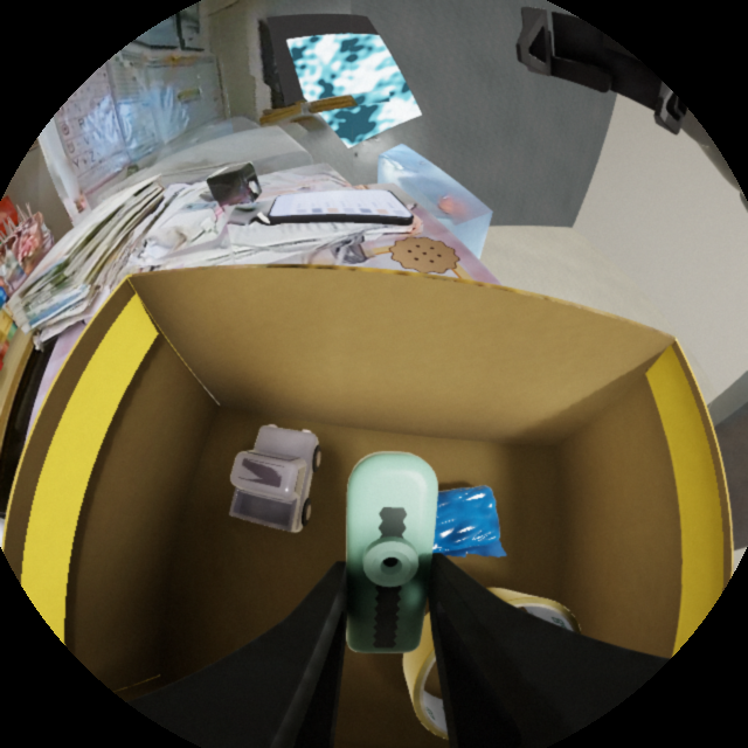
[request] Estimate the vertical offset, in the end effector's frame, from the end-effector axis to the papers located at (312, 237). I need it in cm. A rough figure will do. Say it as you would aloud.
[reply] up: eighteen centimetres
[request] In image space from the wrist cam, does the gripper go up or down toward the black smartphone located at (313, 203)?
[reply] up
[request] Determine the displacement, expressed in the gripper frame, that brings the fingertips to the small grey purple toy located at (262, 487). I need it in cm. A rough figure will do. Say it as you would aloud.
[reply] left: five centimetres / up: zero centimetres / forward: four centimetres
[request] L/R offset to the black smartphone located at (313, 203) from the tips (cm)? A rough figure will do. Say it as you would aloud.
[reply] left: eight centimetres
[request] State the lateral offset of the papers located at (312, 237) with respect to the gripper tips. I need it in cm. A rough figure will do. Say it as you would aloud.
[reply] left: seven centimetres
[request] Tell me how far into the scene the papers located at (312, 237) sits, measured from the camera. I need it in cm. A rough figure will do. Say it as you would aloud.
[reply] twenty-seven centimetres
